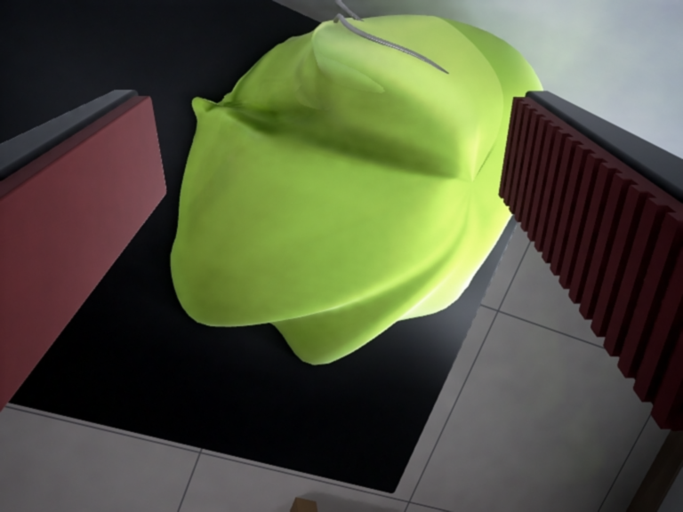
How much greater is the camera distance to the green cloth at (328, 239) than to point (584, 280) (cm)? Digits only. 25.3
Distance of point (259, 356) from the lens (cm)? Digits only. 52.5
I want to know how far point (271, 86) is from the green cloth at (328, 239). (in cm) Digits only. 14.3
